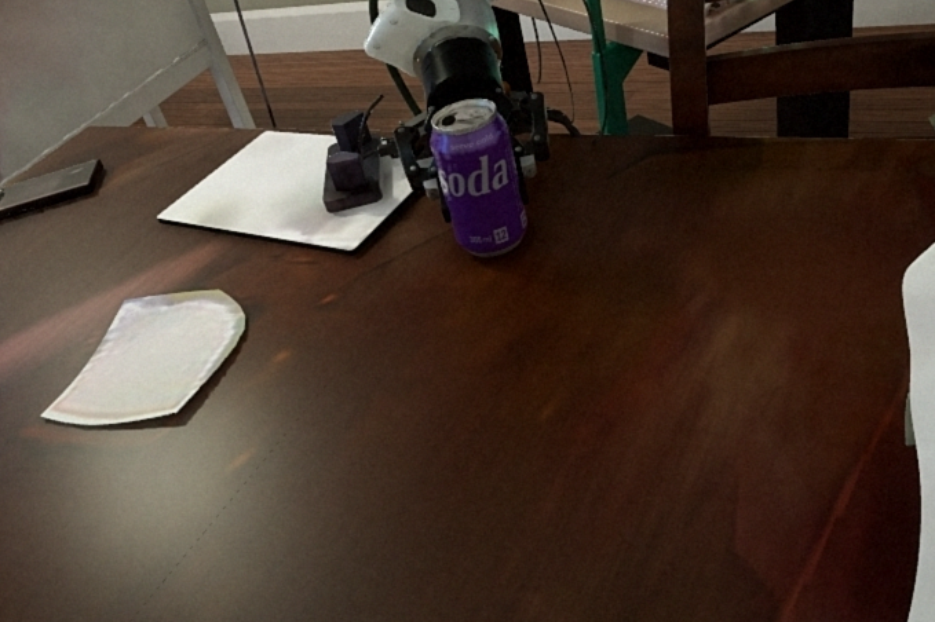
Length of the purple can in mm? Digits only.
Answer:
133
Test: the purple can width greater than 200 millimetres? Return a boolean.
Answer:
false
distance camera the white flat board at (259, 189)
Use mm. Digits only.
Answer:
1014
